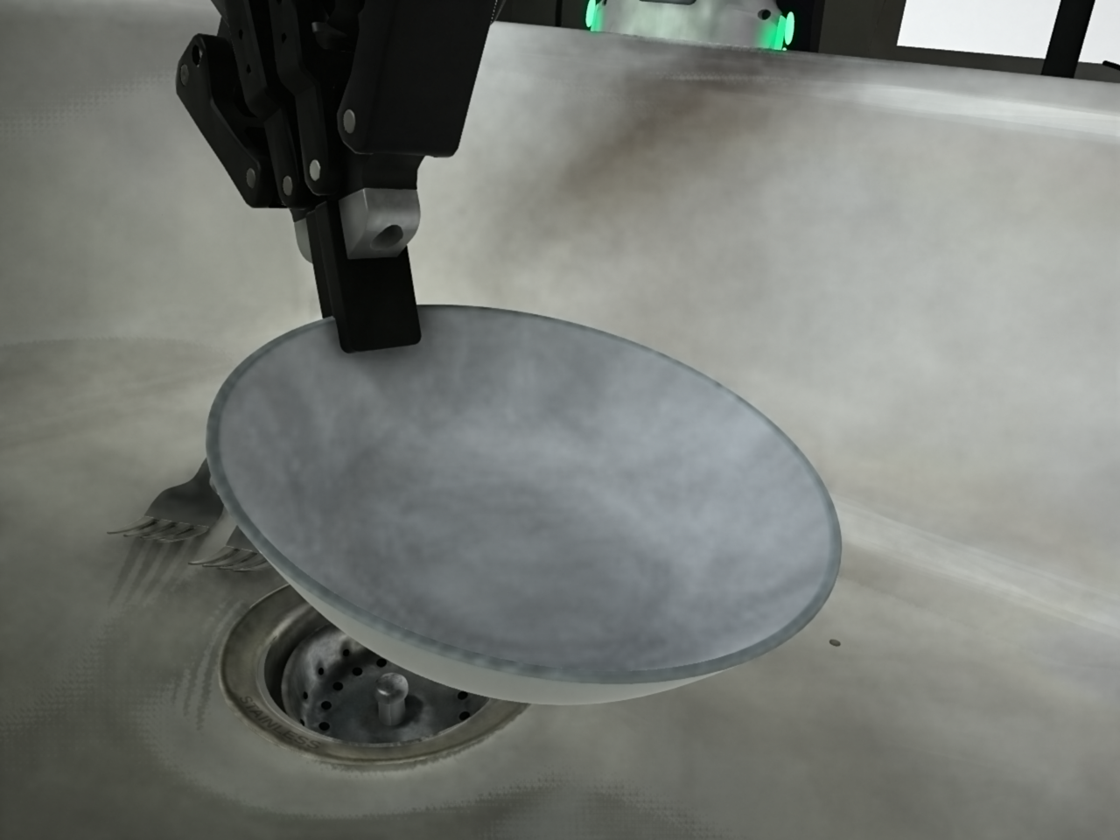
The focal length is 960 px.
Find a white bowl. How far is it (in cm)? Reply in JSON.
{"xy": [713, 530], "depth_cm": 23.5}
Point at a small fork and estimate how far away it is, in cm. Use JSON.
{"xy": [192, 500], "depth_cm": 40.1}
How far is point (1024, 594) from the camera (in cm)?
36.1
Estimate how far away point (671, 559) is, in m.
0.23
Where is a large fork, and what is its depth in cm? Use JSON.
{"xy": [239, 542], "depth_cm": 38.4}
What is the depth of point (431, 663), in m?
0.16
